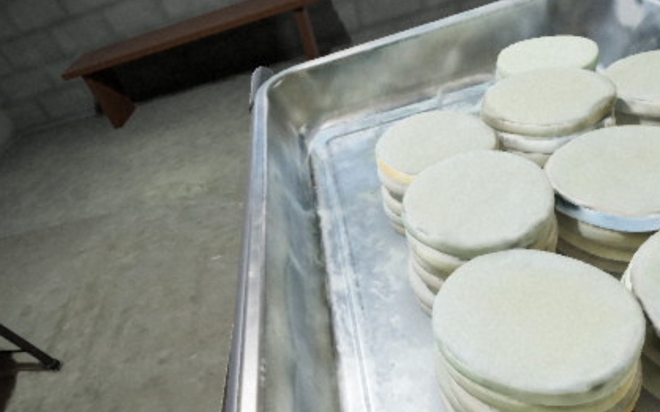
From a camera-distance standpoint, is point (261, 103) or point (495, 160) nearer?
point (495, 160)

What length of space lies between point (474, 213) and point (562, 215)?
50 millimetres

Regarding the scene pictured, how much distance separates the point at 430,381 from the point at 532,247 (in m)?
0.086

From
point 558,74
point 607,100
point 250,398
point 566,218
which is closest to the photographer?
point 250,398

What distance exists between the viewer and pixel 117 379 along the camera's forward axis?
4.052ft

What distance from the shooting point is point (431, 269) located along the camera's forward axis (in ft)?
0.773

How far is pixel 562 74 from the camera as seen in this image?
0.980ft

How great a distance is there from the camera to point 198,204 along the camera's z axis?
1.887 metres

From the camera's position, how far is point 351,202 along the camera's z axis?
1.199ft

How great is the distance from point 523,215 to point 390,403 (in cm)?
11.5

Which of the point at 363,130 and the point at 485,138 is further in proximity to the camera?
the point at 363,130

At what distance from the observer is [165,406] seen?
1129mm

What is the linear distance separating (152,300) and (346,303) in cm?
135.0

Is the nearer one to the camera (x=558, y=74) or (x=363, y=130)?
(x=558, y=74)

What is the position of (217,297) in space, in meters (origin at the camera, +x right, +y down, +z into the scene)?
(-0.361, 0.291, 1.406)

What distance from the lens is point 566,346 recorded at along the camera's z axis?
0.553ft

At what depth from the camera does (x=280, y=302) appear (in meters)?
0.244

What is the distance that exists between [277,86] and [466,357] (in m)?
0.334

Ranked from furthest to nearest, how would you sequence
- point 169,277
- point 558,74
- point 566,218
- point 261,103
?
point 169,277, point 261,103, point 558,74, point 566,218

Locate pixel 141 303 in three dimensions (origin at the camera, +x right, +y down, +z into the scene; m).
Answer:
(-0.636, 0.329, 1.469)

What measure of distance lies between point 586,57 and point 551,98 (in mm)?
114

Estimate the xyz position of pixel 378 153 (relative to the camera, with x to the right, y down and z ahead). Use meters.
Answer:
(0.031, -0.034, 0.303)

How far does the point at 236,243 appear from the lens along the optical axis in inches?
63.17
